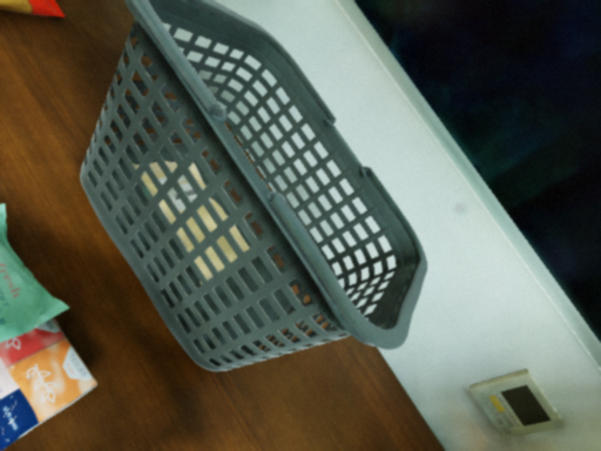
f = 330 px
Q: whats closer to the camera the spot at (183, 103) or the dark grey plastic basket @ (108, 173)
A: spot at (183, 103)
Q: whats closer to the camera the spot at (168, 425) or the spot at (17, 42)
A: spot at (168, 425)
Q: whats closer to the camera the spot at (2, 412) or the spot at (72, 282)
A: spot at (2, 412)
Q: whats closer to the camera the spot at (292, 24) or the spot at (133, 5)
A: spot at (133, 5)
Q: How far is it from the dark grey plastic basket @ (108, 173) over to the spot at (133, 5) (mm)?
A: 187
